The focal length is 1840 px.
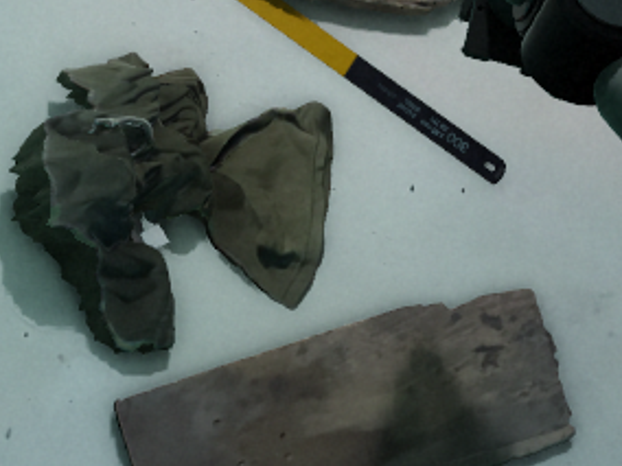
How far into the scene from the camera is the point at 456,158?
5.087ft

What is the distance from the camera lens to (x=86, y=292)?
1.46m

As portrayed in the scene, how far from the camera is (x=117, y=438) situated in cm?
147.2

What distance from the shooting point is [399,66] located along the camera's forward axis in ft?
5.08

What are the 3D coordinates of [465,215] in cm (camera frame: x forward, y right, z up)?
(154.9, 12.9, 1.5)

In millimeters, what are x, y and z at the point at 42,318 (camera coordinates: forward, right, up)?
(1469, -216, -69)

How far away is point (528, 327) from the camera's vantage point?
1541mm

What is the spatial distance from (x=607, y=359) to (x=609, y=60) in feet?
1.86

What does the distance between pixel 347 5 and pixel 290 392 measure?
1.074ft

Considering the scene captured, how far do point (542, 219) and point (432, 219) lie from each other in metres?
0.10

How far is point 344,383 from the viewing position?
150.2 cm

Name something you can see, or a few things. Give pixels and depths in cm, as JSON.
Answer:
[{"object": "olive green cloth", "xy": [156, 154], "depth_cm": 143.4}, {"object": "grey brown wooden plank", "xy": [395, 412], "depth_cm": 150.9}]

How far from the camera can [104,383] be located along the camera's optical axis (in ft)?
4.83

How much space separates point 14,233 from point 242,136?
0.20 metres

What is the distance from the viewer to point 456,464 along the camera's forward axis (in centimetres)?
151.7
